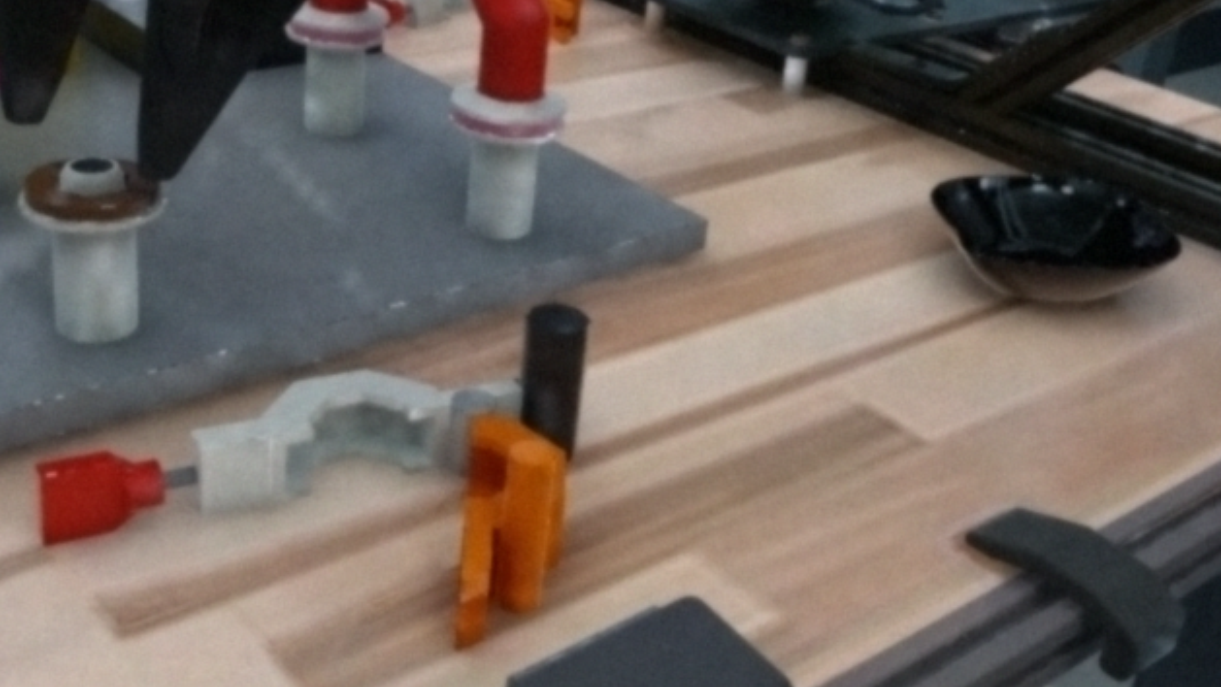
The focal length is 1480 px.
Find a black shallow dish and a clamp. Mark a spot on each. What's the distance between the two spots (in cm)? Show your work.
Black shallow dish: pixel (1064, 259), depth ≈ 58.2 cm
Clamp: pixel (332, 412), depth ≈ 41.0 cm
Gap in the image plane ≈ 26.5 cm
Depth gap = 58.2 − 41.0 = 17.2 cm
Total distance = √(gap in the image plane² + depth gap²) = √(26.5² + 17.2²) = 31.6 cm
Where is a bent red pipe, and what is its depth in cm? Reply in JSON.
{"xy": [507, 10], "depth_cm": 48.6}
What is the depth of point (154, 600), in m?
0.349
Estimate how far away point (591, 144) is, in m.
0.653
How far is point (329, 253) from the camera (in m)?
0.495
